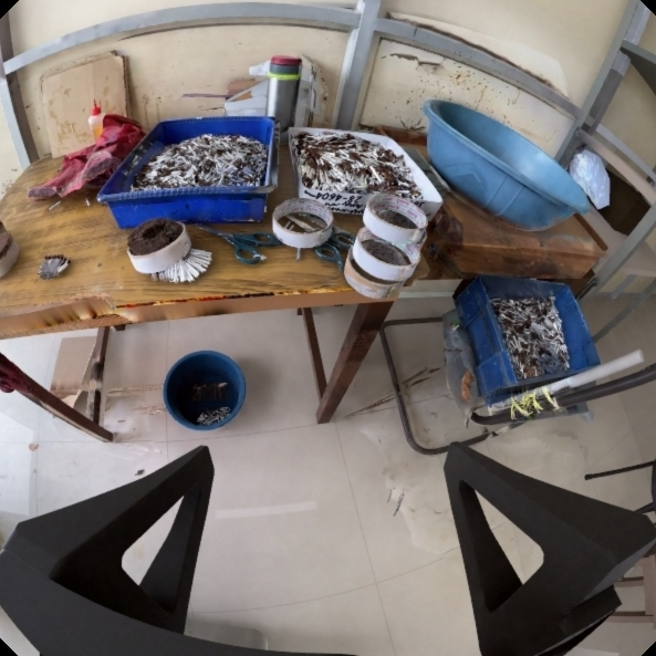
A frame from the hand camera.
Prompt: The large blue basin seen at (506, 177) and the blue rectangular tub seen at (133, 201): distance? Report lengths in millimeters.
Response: ~643 mm

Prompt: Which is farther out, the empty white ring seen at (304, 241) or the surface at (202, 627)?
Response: The surface at (202, 627)

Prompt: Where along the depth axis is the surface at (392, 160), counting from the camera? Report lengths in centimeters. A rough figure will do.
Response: ~58 cm

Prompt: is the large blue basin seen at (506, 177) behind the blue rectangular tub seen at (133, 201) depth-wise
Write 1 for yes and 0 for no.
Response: 1

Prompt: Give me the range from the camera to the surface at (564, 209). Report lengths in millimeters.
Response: ~495 mm

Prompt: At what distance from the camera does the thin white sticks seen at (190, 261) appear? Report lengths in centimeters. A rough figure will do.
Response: ~36 cm

